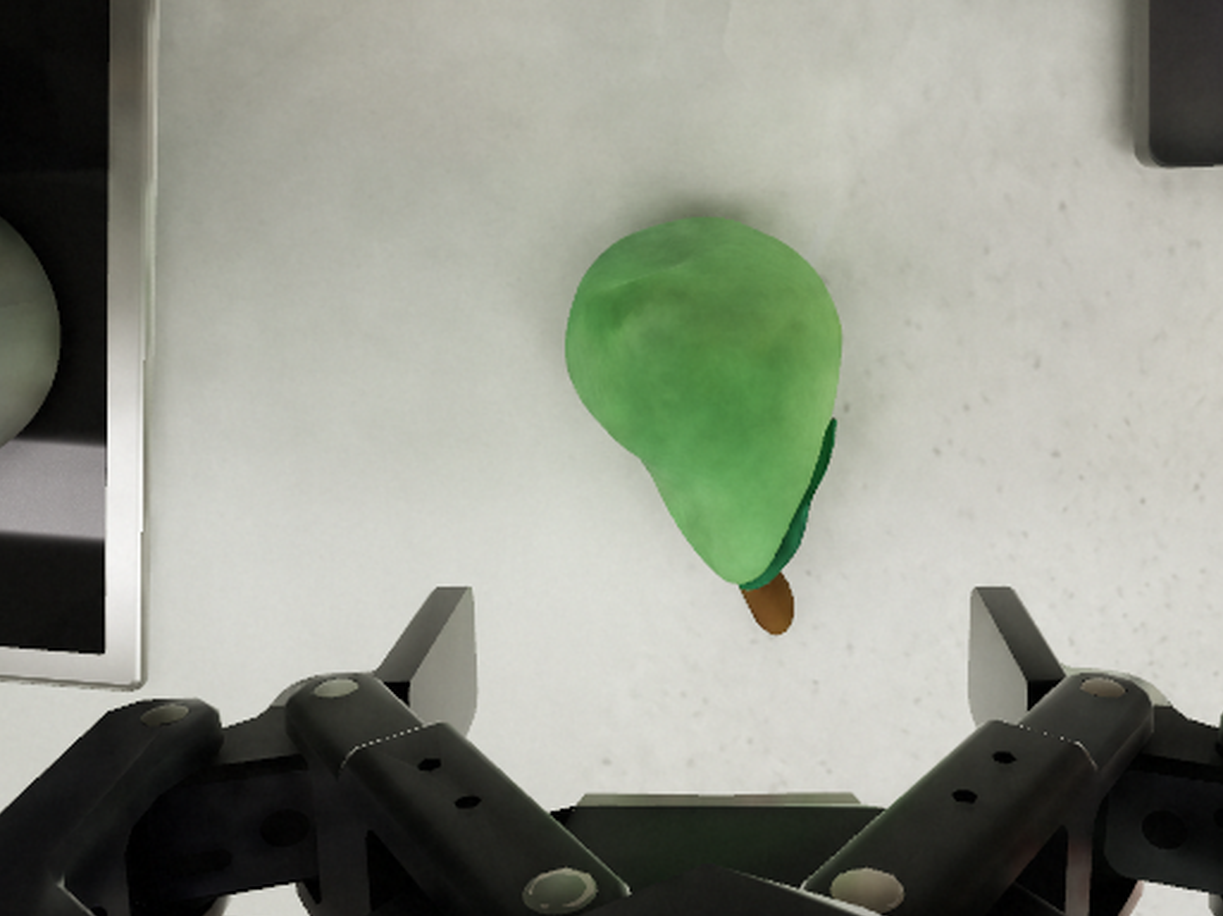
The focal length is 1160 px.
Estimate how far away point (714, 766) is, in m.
0.313
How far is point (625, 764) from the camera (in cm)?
31.3
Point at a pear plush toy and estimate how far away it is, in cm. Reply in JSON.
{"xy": [671, 325], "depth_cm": 22.9}
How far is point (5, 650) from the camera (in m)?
0.302
